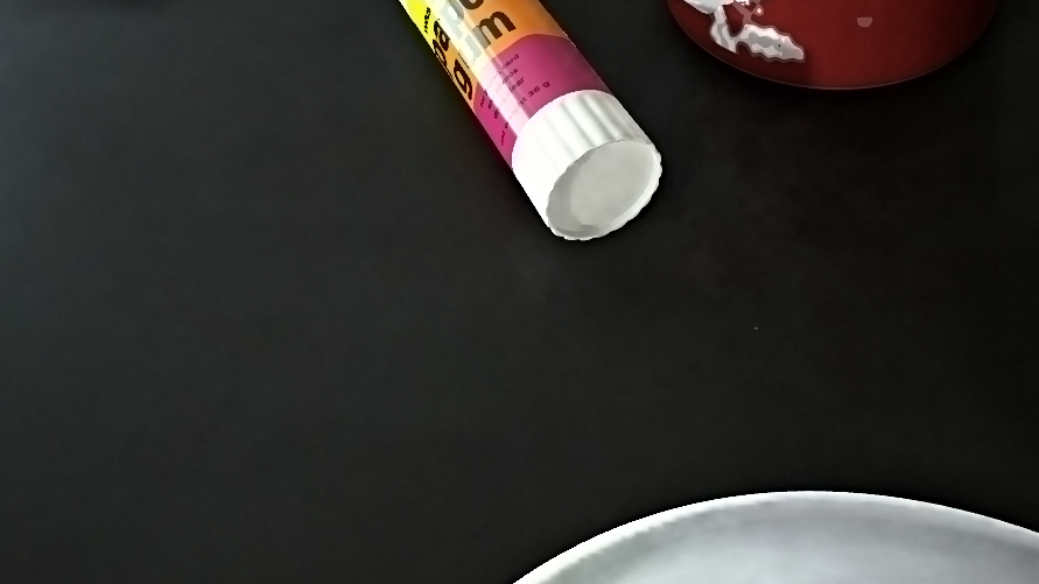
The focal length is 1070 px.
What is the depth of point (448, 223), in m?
0.26
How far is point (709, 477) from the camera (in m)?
0.22
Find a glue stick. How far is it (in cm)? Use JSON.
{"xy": [507, 86], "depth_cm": 24.7}
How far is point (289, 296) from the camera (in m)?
0.25
